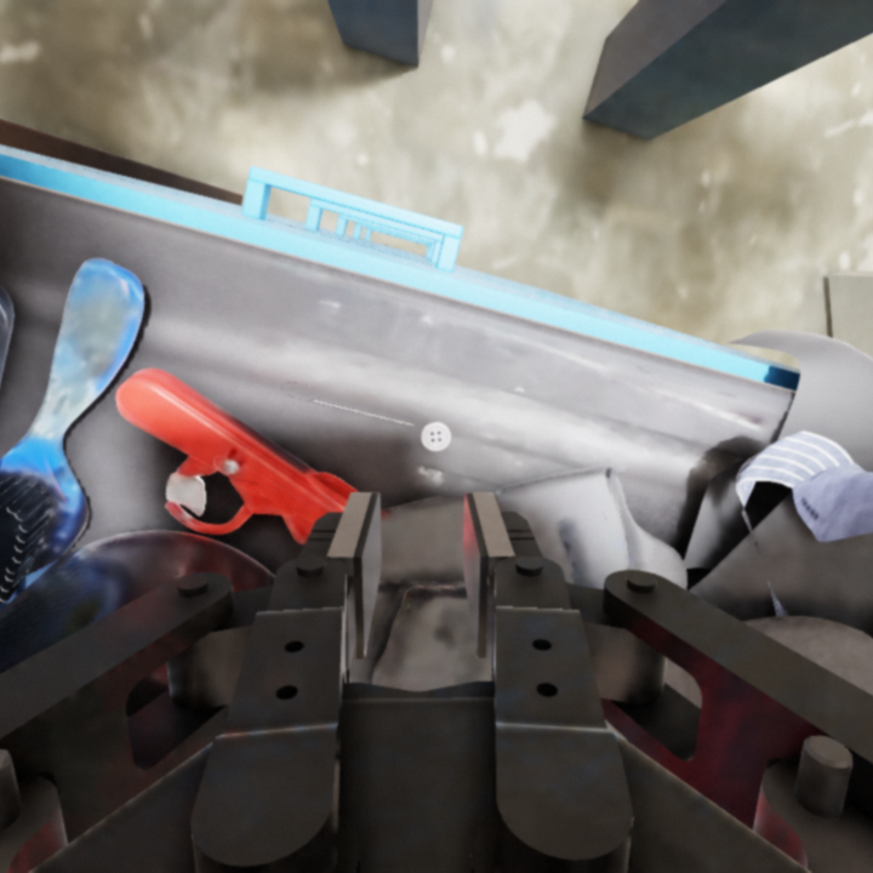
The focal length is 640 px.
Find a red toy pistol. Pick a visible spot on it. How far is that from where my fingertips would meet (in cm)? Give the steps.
Where the fingertips would meet: at (421, 542), depth ≈ 15.3 cm
Red toy pistol: at (210, 428), depth ≈ 22.5 cm
Forward = object depth − fingertip depth = 22.5 − 15.3 = 7.2 cm
Right of the fingertips ≈ -7.7 cm
Down from the fingertips ≈ -2.8 cm
Total distance = √(forward² + right² + down²) = √(7.2² + (-7.7)² + (-2.8)²) = 10.9 cm
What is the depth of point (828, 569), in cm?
23.3
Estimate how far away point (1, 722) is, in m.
0.08
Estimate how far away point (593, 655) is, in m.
0.11
